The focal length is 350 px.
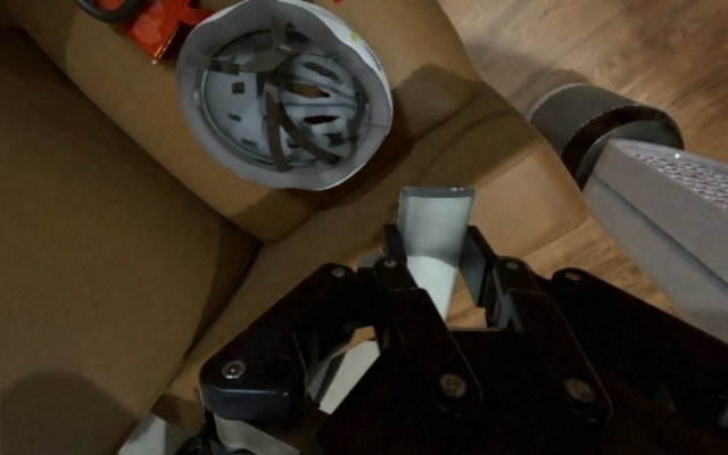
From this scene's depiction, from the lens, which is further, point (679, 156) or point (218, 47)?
point (679, 156)

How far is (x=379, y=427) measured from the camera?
0.07 m

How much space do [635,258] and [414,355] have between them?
1.731 ft

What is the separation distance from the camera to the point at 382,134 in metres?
0.42

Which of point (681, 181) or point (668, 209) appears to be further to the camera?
point (681, 181)

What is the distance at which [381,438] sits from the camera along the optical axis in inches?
2.64

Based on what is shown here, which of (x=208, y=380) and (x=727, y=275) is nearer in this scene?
(x=208, y=380)

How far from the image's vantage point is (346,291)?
0.372ft

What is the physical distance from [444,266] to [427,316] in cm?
7.9

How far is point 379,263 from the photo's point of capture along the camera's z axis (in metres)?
0.12

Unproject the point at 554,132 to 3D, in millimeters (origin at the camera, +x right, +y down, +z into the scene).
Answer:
(410, -205, 760)

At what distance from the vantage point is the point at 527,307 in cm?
9.5

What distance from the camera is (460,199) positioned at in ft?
0.48

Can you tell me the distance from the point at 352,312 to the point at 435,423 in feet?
0.18

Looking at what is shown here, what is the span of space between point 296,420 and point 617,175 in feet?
2.03

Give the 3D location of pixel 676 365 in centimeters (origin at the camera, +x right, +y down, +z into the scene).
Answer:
(7.7, 3.4, 8.7)

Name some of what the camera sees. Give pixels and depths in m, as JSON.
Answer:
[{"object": "bike helmet", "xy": [262, 152], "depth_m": 0.478}]

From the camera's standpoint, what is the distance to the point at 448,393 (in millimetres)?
69
